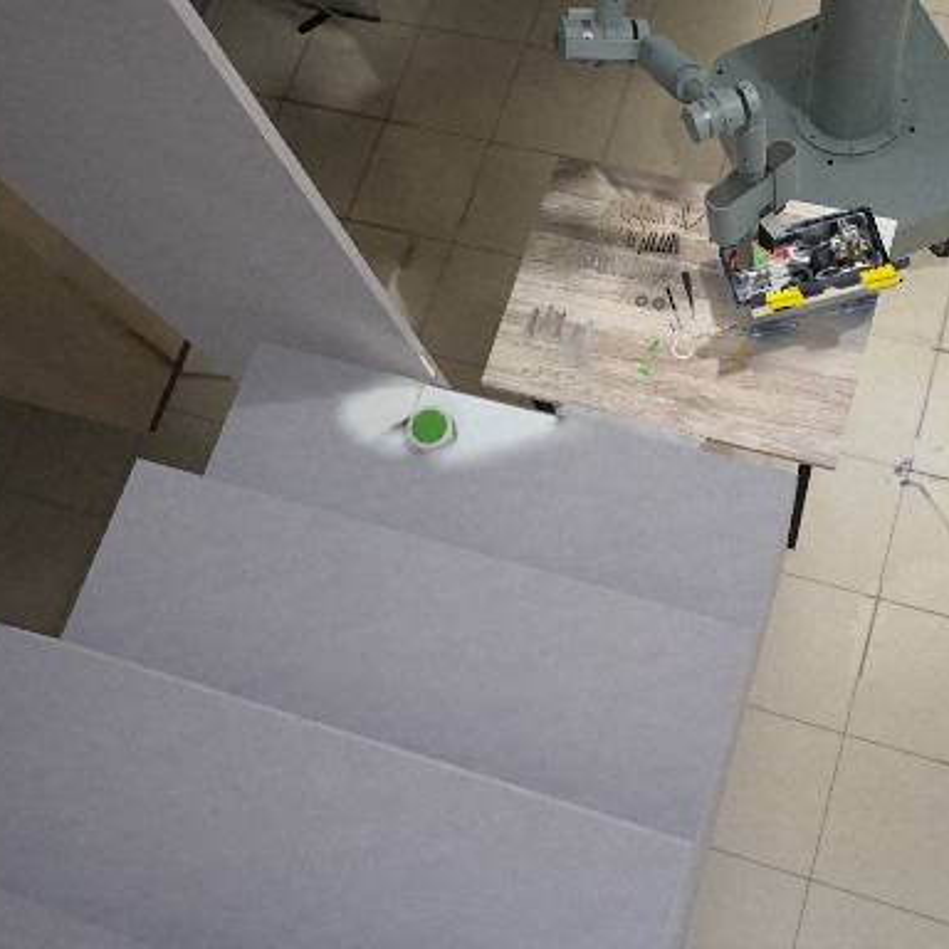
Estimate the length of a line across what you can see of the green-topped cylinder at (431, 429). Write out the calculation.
Actual size ~ 7.4 cm
Opposite edges: (431, 405), (431, 452)
Size in pixels = 452 - 405 = 47 px
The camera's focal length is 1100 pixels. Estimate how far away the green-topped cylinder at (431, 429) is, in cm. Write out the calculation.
Distance = focal length * actual size / size in pixels = 1100 * 7.4 / 47 = 173.2 cm
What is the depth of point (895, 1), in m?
1.961
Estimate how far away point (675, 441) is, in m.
1.759
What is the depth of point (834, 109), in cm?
225.5
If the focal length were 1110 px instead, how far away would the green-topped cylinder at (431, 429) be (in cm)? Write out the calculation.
Distance = focal length * actual size / size in pixels = 1110 * 7.4 / 47 = 174.8 cm
